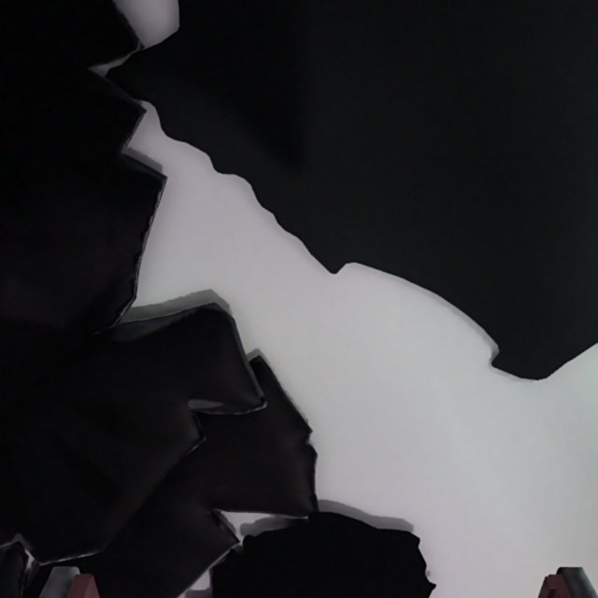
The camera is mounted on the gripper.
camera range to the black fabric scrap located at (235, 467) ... 23.2 cm
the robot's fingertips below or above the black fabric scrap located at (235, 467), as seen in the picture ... below
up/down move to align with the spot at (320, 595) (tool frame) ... 12.9 cm down
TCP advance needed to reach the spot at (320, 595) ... 7.1 cm
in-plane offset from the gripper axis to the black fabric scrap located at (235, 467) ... 2.8 cm left, 7.1 cm down
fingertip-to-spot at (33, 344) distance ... 13.6 cm
